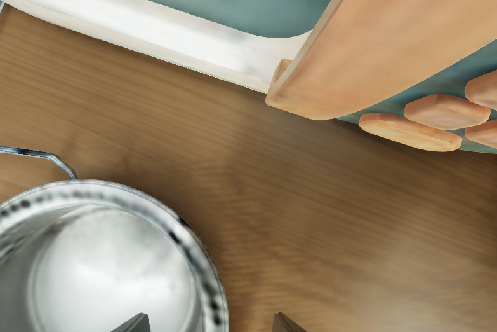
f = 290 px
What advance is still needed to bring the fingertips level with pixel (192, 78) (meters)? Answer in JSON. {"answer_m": 0.073}
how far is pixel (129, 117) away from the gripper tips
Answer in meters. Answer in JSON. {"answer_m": 0.089}
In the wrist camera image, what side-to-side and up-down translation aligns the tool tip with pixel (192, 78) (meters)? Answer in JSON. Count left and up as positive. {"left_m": 0.009, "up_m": 0.065}
